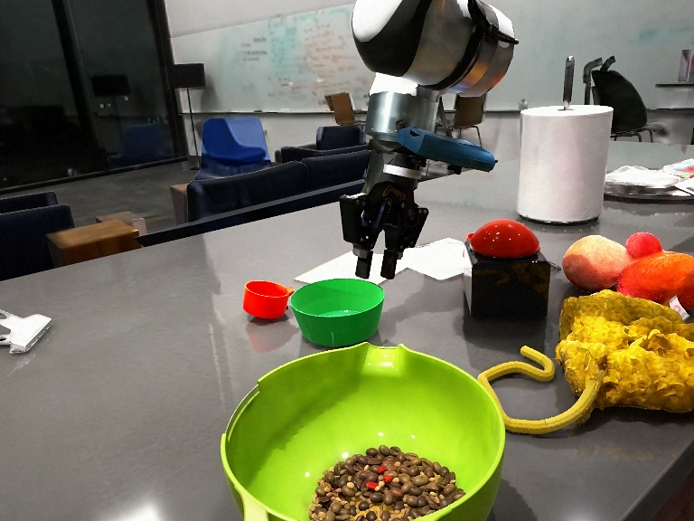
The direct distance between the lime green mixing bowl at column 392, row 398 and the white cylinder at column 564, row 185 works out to 72.0 centimetres.
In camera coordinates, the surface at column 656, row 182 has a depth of 119.0 centimetres.
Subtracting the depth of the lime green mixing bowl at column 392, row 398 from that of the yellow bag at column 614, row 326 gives 7.1 centimetres.
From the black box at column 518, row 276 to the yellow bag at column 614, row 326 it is 15.1 centimetres.
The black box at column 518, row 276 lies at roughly 64.1 centimetres from the camera.
